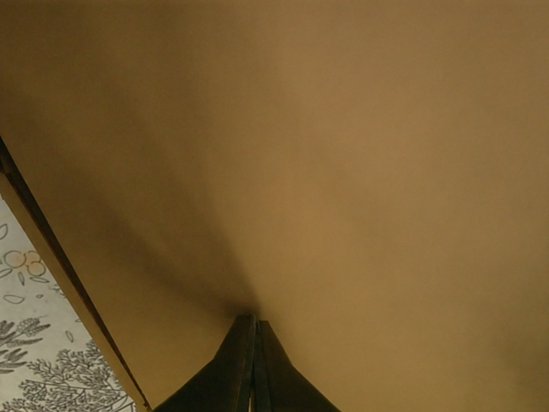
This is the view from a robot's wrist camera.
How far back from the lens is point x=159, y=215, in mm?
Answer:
135 millimetres
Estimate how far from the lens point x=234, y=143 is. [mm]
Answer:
127 millimetres
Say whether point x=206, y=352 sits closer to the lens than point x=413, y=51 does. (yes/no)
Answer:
no
